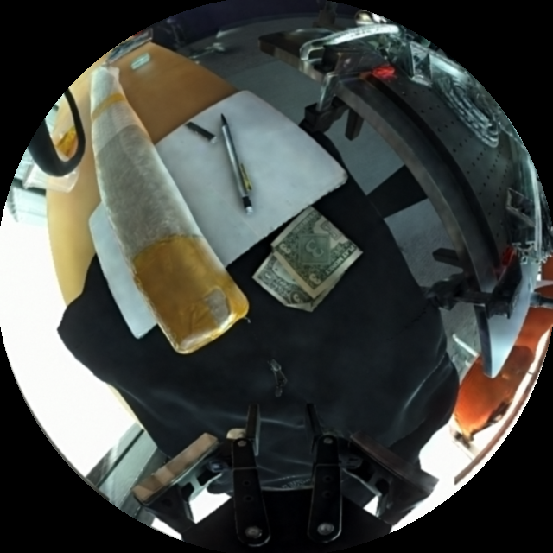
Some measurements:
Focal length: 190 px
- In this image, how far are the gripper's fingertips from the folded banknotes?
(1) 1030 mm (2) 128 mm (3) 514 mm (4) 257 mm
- (2)
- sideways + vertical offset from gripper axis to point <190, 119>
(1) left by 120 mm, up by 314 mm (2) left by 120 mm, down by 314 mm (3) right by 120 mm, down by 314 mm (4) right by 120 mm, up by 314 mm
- (1)
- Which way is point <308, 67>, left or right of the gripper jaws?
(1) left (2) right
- (2)
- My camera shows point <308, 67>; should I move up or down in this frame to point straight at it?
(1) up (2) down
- (1)
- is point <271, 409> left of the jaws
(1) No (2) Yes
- (2)
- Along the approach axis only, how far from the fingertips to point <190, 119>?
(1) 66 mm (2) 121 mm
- (1)
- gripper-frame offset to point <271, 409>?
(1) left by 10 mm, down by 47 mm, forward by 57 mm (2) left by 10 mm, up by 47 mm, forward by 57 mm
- (1)
